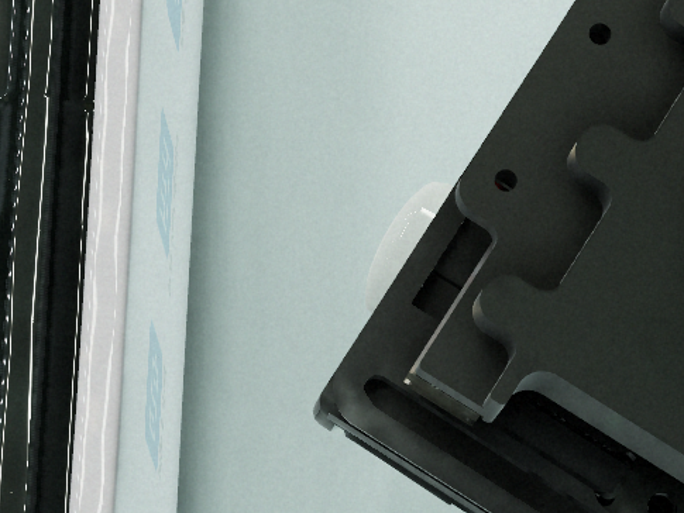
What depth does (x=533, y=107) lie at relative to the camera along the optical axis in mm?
467

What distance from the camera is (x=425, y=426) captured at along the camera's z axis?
18.58 inches

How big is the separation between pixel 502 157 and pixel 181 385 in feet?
0.423

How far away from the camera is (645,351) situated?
457 mm

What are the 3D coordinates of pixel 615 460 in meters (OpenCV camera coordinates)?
(0.030, 0.022, 0.471)

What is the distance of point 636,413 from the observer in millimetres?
455

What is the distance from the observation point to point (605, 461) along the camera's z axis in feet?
1.545

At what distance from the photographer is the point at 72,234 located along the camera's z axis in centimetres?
54.2

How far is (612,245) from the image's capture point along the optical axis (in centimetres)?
45.9

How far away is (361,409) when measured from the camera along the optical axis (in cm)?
46.9

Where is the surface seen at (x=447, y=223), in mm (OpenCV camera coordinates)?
(12, -4, 475)

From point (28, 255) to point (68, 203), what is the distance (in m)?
0.011

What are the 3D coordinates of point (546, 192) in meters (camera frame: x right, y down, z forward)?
(0.022, -0.007, 0.465)

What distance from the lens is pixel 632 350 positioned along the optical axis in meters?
0.456
